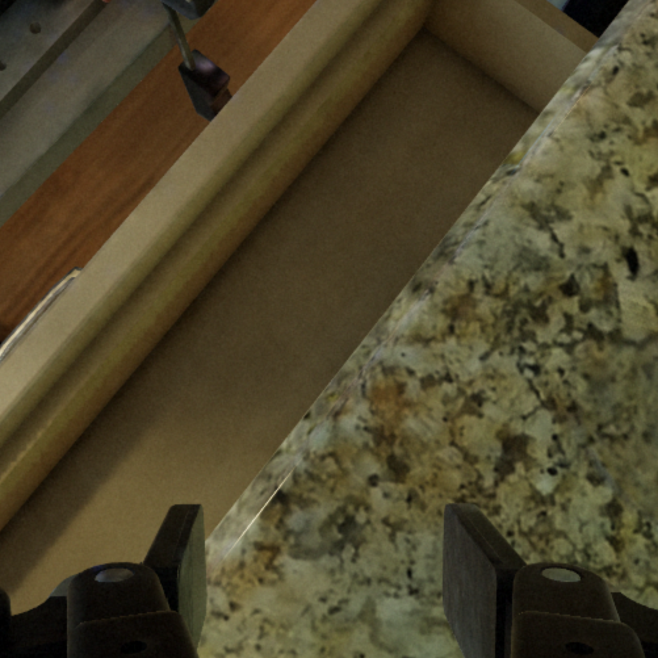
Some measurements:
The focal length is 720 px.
### How far off is the surface at (222, 591) from whoever took this picture?
The camera is 27.5 cm from the surface at (222, 591).

### How far back from the lens is the surface at (158, 58)?
Its depth is about 39.6 cm.

### Say the depth of the surface at (348, 435).
Close to 28.9 cm.

### Depth to the surface at (329, 226), please.
Its depth is about 44.6 cm.

### Is it the surface at (183, 623) or the surface at (95, 34) that's farther from the camera?
The farther one is the surface at (95, 34).

### Report the point-to-point distance between the surface at (95, 34) and the surface at (571, 372).
Approximately 29.1 cm.

